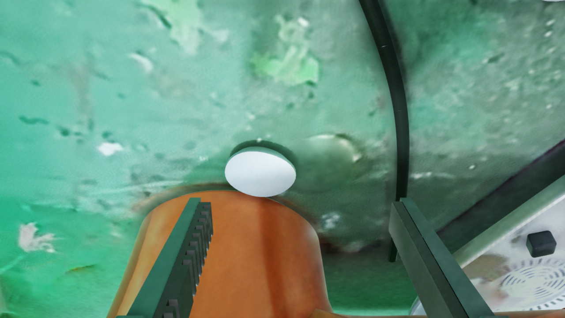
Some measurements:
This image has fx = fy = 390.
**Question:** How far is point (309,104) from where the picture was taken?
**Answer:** About 19.5 centimetres

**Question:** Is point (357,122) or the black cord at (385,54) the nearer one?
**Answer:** The black cord at (385,54)

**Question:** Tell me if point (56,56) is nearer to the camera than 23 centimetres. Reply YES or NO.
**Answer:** YES

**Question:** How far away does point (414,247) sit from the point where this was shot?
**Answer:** About 10.6 centimetres

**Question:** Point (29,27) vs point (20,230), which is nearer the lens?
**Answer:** Point (29,27)

